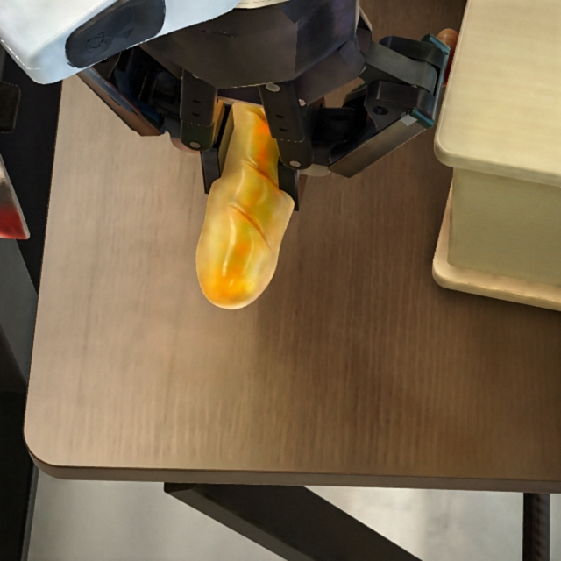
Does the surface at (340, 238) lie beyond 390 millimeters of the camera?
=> Yes.
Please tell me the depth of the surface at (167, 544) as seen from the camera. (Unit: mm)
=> 1472 millimeters.
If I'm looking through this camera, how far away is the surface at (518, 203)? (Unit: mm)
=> 703 millimeters.
